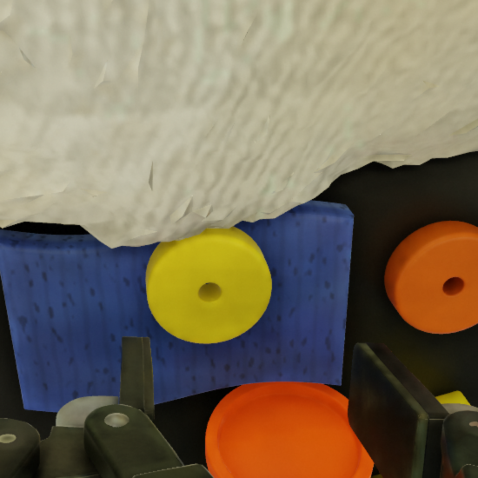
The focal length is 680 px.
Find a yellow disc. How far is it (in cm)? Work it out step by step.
Position in the image: (191, 262)
Endpoints: (148, 304), (268, 269)
Size in pixels = √((268 - 148)² + (304 - 269)²) = 125 px
Real size ≈ 3.6 cm
Distance = focal length · real size / size in pixels = 680 · 3.6 / 125 = 19.6 cm
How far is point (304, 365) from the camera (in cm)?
21.9
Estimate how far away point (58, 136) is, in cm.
15.9
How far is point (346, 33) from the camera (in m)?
0.16
